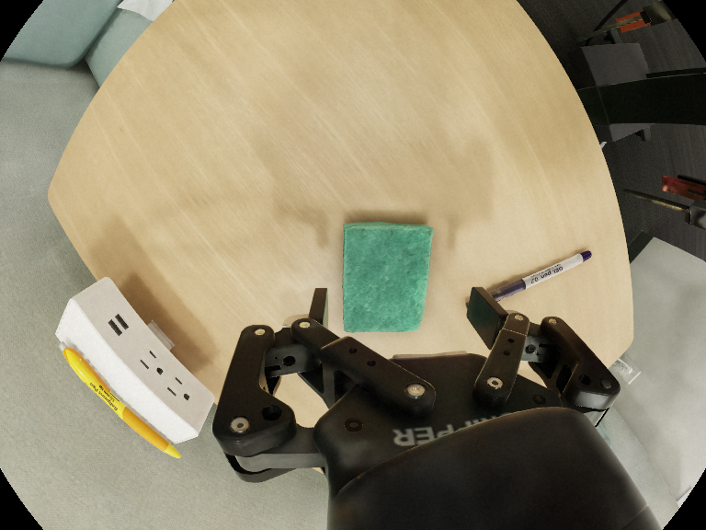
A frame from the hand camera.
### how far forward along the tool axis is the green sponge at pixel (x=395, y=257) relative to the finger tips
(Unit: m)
0.024 m

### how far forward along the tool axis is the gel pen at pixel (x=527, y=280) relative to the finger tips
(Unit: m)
0.032 m

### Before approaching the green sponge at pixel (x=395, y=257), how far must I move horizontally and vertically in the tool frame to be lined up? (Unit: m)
right by 0.002 m, then up by 0.015 m

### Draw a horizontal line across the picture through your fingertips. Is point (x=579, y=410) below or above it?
below

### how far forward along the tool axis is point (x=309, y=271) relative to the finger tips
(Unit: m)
0.039 m

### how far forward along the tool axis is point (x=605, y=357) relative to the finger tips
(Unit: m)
0.039 m

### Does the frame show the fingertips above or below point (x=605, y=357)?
above

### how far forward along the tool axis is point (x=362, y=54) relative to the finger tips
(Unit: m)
0.042 m

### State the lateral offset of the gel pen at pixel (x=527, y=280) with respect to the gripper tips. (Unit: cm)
right by 12.2 cm

